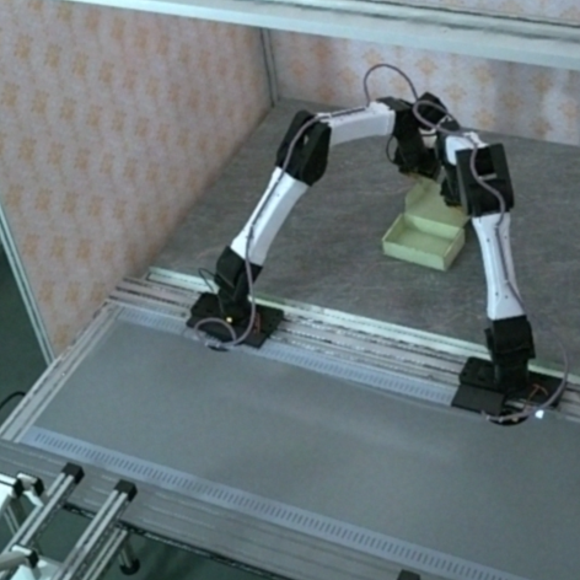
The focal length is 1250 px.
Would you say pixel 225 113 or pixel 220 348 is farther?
pixel 225 113

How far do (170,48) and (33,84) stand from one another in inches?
19.38

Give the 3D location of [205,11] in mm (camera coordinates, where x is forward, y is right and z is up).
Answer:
(1782, -121, 399)

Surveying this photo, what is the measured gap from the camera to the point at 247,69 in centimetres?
314.7

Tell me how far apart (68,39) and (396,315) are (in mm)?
872

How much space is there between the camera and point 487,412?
2.378 meters

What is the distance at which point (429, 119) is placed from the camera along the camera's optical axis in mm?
2686

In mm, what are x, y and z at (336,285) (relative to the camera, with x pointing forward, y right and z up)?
(2712, 100, 9)

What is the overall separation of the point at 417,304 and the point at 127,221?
67.6 centimetres

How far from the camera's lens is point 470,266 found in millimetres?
2703

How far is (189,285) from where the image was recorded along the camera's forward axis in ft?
9.194

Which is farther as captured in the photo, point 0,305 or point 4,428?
point 0,305

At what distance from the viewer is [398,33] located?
165.9 centimetres

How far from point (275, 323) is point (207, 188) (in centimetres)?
60.0

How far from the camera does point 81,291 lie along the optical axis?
2.686 m

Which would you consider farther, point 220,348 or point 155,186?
point 155,186

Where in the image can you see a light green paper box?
(419, 207)

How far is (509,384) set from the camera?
2383 mm
